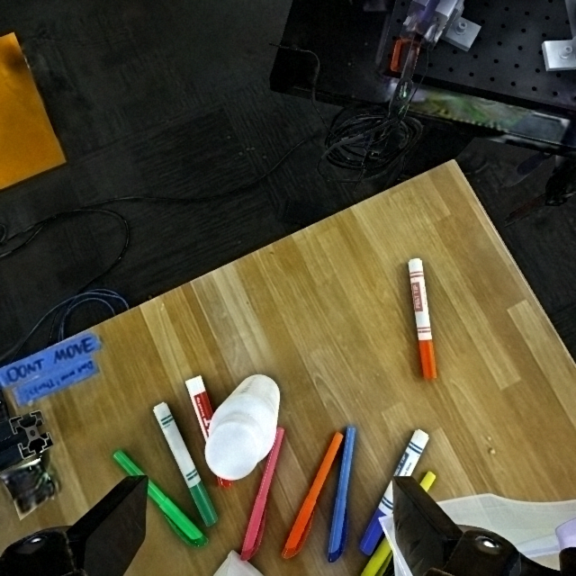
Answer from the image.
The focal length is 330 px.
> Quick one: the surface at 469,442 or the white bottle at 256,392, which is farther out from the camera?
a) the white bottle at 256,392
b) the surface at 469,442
b)
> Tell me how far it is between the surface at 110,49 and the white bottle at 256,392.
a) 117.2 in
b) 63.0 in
b)
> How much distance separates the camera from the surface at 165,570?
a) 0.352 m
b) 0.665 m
a)
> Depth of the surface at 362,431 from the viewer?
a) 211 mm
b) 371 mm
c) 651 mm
b)
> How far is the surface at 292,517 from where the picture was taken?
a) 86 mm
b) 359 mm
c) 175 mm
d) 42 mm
b)
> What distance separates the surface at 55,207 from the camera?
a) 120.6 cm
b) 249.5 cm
a)
